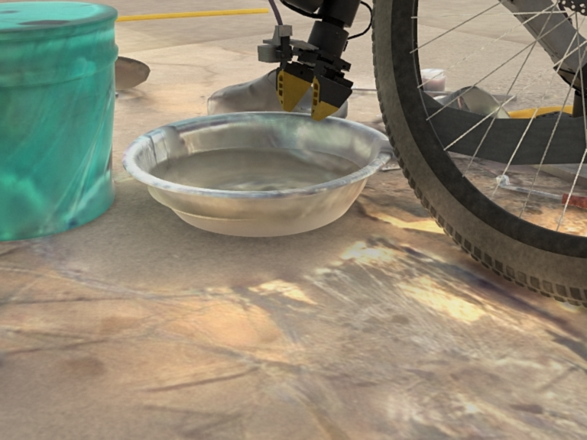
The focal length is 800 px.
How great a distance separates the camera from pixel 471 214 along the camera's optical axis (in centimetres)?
96.5

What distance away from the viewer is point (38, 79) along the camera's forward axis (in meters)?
1.006

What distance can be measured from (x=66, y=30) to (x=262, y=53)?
0.994ft

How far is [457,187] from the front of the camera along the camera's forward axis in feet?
3.220

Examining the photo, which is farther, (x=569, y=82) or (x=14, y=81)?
(x=569, y=82)

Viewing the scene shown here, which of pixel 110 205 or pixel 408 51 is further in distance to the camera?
pixel 110 205

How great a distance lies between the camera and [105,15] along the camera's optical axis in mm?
1089

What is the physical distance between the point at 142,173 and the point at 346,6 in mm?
417

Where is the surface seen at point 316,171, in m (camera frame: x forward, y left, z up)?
(1.237, -0.035, 0.075)

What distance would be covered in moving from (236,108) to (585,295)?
823mm

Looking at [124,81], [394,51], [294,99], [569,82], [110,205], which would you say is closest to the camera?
[394,51]

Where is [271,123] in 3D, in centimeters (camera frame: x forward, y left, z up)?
(129.3, 3.5, 15.7)

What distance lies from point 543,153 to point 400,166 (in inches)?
7.86

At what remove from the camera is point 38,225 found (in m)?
1.084

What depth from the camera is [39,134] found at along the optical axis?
1026mm

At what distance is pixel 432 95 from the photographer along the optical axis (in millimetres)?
1750

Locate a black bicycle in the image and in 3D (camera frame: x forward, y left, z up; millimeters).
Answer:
(551,139), at (927, -300, 94)

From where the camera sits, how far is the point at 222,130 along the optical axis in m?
1.288
